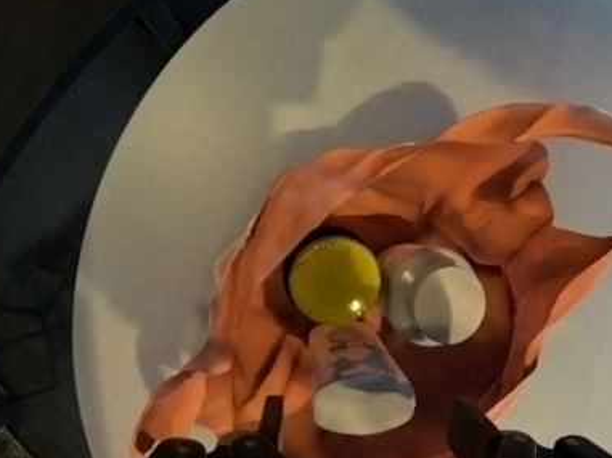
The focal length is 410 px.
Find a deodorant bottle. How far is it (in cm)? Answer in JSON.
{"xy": [354, 336], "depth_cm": 24.8}
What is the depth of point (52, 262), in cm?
133.9
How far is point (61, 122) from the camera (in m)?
1.263
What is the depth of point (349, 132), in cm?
27.6
